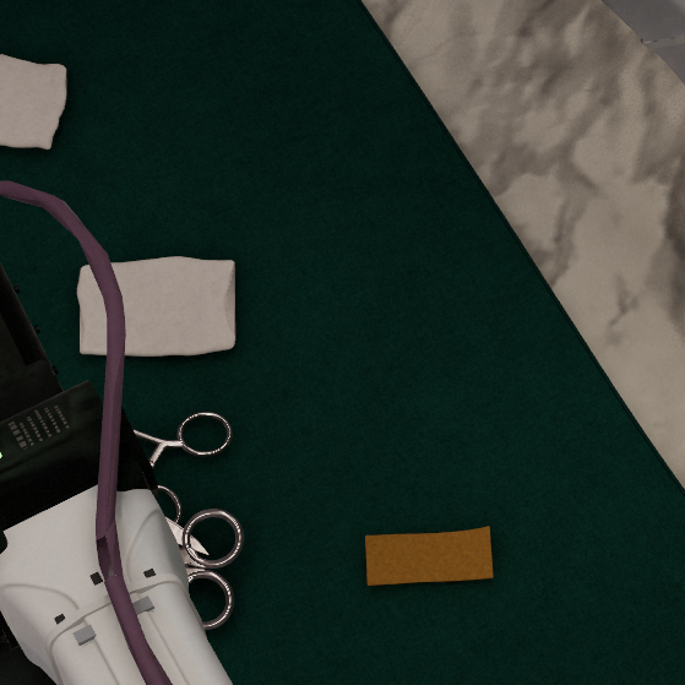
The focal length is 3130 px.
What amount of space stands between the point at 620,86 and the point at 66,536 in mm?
548

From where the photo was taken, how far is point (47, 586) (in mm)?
1042

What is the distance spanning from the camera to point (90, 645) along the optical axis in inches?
40.29

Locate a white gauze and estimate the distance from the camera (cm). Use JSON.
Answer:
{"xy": [9, 93], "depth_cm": 152.4}

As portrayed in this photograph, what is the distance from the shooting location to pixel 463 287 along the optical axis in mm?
1472

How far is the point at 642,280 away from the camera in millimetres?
1472

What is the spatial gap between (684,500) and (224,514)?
0.209 meters

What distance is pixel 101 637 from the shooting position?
1022mm

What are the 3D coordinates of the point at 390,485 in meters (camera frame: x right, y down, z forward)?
(0.022, 0.066, 1.434)

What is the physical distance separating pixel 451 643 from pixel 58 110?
0.331 meters

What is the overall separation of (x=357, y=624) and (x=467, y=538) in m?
0.064

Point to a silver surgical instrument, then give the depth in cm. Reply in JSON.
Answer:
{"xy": [190, 560], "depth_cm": 140.8}

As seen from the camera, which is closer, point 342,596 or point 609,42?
point 342,596

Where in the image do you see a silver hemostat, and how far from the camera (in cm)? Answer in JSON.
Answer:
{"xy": [163, 444], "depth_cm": 144.2}

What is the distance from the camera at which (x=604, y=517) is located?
1421 mm

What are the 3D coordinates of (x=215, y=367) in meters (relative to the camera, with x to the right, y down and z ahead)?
(-0.060, 0.011, 1.464)

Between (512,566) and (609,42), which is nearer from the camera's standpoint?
(512,566)

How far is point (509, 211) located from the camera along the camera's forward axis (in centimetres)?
149.1

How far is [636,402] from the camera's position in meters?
1.446
